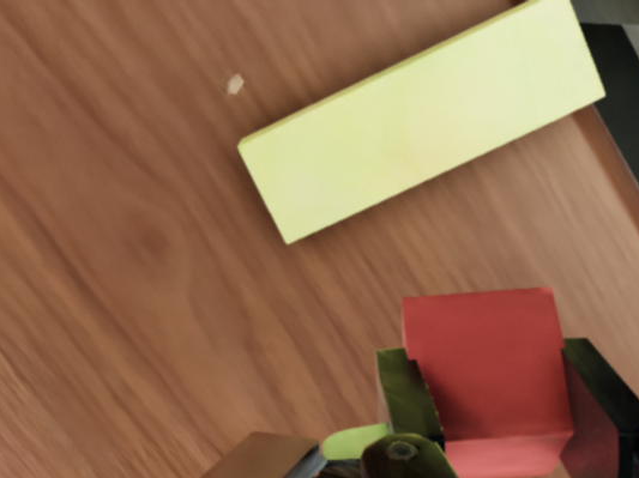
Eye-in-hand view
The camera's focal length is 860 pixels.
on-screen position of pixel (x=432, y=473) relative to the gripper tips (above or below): below
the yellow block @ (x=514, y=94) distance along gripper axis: 6.5 cm
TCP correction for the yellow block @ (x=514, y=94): 1.9 cm right, 5.0 cm up
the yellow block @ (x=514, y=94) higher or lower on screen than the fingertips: higher
